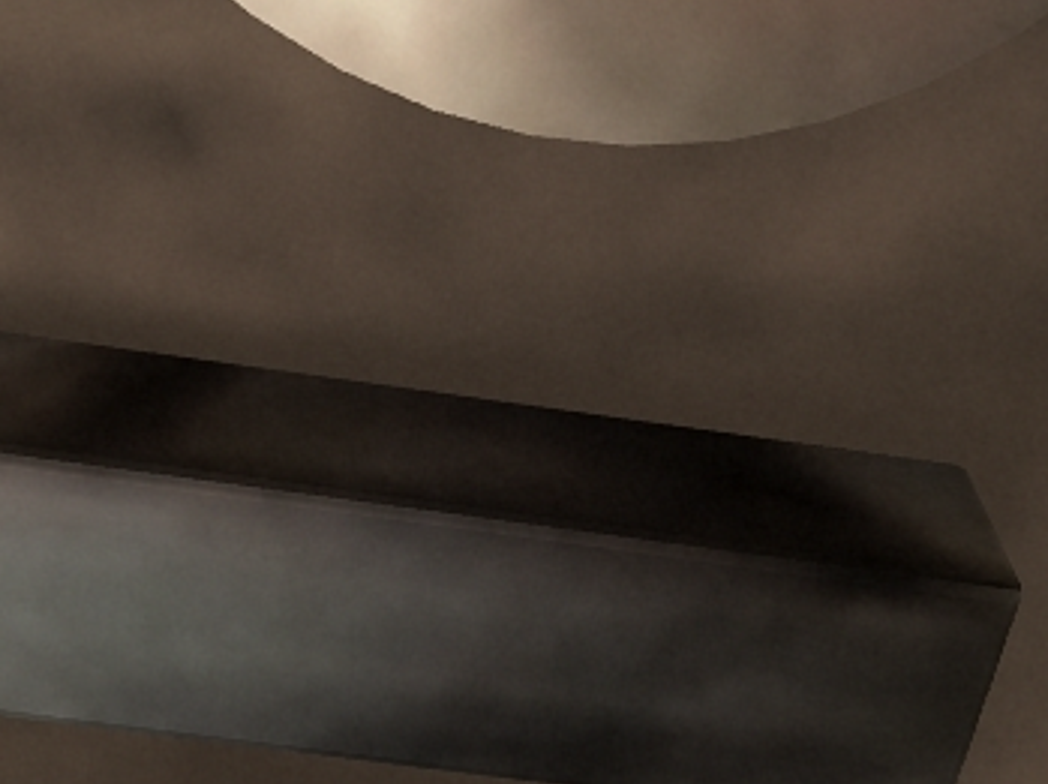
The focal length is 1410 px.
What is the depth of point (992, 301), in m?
0.10
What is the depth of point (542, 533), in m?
0.08
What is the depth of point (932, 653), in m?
0.09
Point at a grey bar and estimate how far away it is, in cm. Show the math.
Pixel: (427, 641)
Opposite edges: (279, 750), (329, 379)
Size in pixels = √((329 - 279)² + (750 - 379)²) = 374 px
True size ≈ 2.5 cm
Distance from the camera = focal length · true size / size in pixels = 1410 · 2.5 / 374 = 9.4 cm
